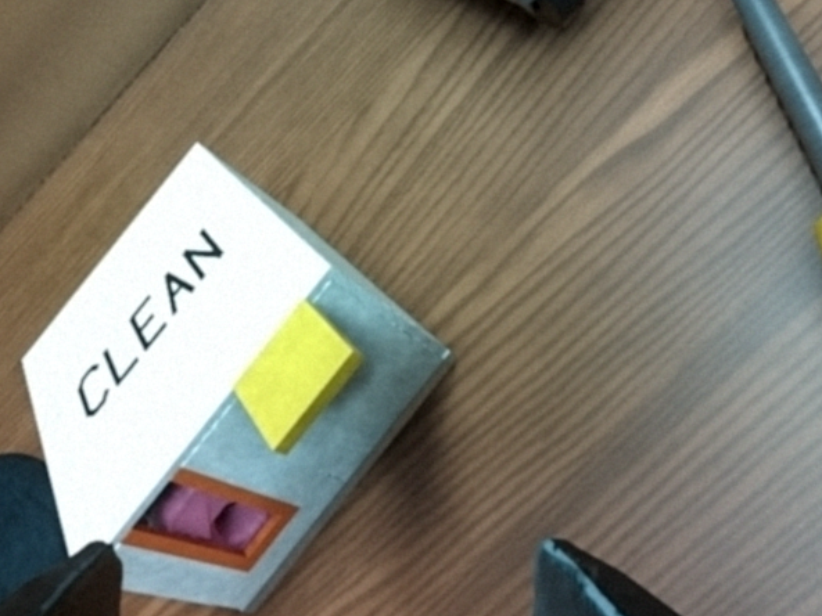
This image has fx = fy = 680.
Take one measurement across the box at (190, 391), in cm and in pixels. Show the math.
Actual size ≈ 12.3 cm
Edges: (72, 297), (336, 508)
Size in pixels = sqrt((336 - 72)^2 + (508 - 297)^2) = 338 px
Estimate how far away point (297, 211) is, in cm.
31.5
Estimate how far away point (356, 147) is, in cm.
31.2
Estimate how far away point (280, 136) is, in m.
0.36
